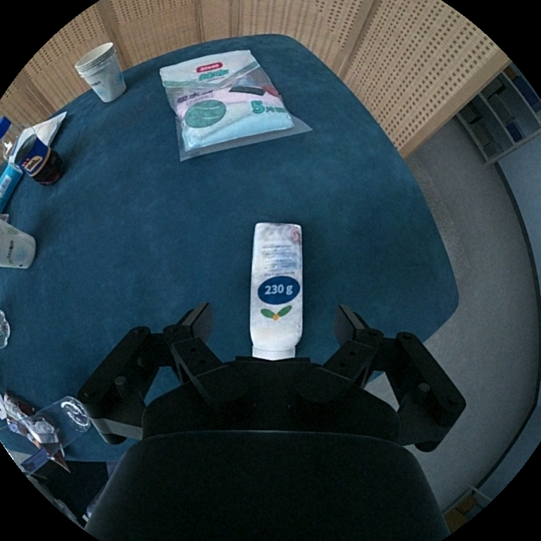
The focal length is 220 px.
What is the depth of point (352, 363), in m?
0.071
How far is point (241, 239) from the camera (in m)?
0.237
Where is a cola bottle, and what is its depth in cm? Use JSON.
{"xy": [47, 164], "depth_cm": 18.2}
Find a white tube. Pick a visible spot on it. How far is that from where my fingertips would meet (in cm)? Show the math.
Where the fingertips would meet: at (273, 314), depth ≈ 15.3 cm
White tube: at (277, 320), depth ≈ 18.5 cm
Ahead = object depth − fingertip depth = 18.5 − 15.3 = 3.2 cm
Right of the fingertips ≈ 0.4 cm
Down from the fingertips ≈ 1.2 cm
Distance = √(ahead² + right² + down²) = √(3.2² + 0.4² + 1.2²) = 3.4 cm
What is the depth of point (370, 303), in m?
0.243
